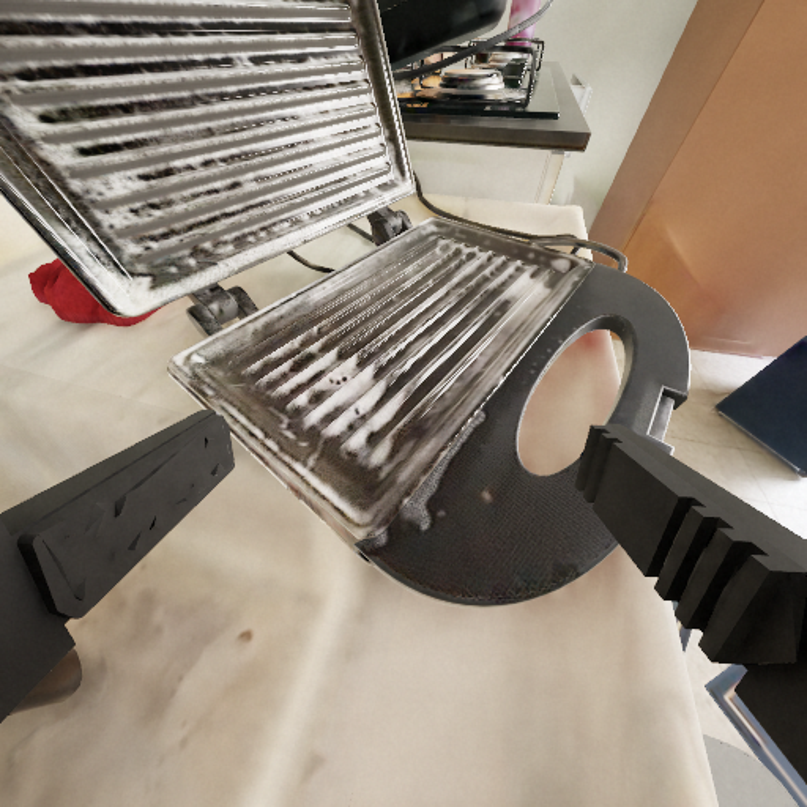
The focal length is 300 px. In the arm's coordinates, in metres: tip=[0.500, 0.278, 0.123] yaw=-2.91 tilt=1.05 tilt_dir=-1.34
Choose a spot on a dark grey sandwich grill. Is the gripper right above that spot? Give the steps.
Dark grey sandwich grill: at (448, 353)
Where the gripper would land: (404, 501)
Error right in the picture ≈ 0.017 m
Error up in the picture ≈ 0.077 m
Picture right, in the arm's axes = (cos(yaw), sin(yaw)) = (cos(-2.91), sin(-2.91)) = (-0.973, -0.230)
Picture up, in the arm's axes = (-sin(yaw), cos(yaw)) = (0.230, -0.973)
Move = error right × picture right + error up × picture up = 0.017 × (-0.973, -0.230) + 0.077 × (0.230, -0.973) = (0.001, -0.079) m
New position = tip + move = (0.500, 0.278) + (0.001, -0.079) = (0.501, 0.199) m
Length of the move = √(0.001² + (-0.079)²) = 0.079 m
Lined up (within 0.02 m)? 0.079 ≥ 0.02, so no
